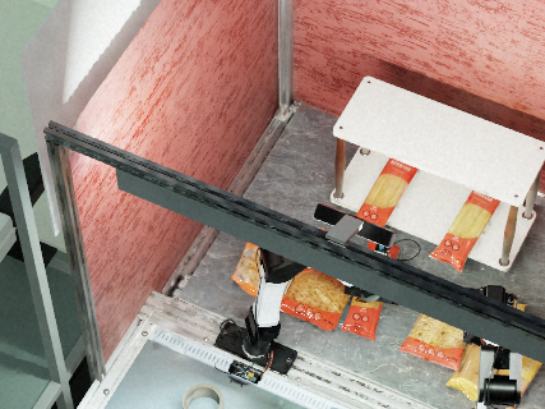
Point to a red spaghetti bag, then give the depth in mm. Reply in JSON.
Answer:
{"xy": [465, 223], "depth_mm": 4395}

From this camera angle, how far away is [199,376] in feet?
13.927

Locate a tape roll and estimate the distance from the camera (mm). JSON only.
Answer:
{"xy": [193, 394], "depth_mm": 4181}

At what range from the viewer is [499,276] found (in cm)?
440.6

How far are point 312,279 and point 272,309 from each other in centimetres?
27.7

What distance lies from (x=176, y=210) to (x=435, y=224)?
1122 mm

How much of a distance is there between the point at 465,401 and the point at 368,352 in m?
0.270

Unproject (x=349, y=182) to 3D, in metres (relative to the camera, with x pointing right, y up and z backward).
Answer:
(0.199, 0.058, -4.511)

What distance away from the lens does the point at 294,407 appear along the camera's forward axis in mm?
4192

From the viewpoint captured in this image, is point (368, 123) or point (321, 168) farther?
point (321, 168)

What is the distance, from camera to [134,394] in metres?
4.217

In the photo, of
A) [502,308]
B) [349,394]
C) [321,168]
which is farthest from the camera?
[321,168]

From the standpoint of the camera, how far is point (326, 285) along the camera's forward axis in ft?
14.289

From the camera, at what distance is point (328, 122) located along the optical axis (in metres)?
4.713

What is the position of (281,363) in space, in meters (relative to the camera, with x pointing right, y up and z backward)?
(0.022, -0.390, -4.251)

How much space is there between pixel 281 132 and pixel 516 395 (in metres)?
1.281

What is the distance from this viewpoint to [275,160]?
4.637m

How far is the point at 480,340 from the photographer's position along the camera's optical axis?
163.70 inches

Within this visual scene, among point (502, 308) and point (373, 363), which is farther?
point (373, 363)
